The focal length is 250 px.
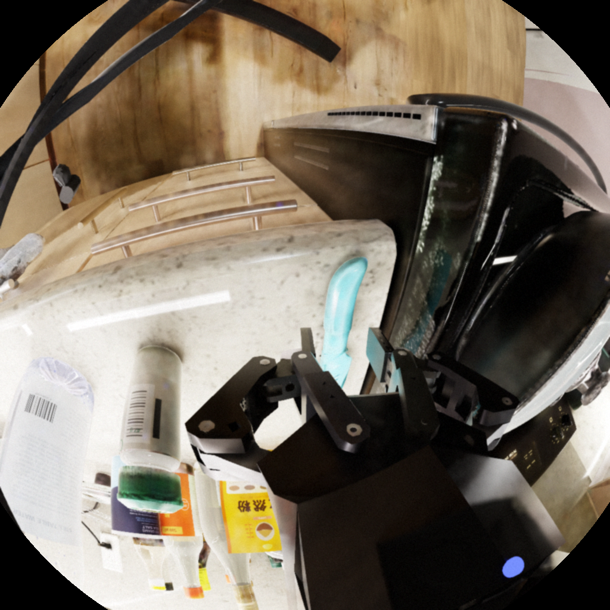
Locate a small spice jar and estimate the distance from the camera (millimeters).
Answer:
(154, 377), 141 millimeters

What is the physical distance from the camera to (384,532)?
2.8 centimetres

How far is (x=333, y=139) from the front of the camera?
0.234m

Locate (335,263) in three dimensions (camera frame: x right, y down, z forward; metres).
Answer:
(0.020, -0.027, 0.163)

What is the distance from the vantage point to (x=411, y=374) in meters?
0.099

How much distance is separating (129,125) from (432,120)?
3.248 ft

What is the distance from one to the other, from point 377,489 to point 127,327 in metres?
0.181

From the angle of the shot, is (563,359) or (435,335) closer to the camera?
(563,359)

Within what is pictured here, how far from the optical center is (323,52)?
1.707ft

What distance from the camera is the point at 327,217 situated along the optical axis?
27.2 cm

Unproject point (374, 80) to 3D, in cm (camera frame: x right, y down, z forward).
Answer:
(27.3, -88.1, 67.6)

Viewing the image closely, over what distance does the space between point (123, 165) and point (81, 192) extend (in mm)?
226

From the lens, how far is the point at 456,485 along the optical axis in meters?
0.030

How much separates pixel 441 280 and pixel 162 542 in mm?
554

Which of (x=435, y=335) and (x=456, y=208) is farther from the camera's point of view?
(x=435, y=335)

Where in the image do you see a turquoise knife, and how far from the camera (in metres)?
(347, 293), 0.165 metres

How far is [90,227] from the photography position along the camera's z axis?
330 millimetres

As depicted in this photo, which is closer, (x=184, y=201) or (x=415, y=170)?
(x=415, y=170)

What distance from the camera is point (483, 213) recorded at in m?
0.093
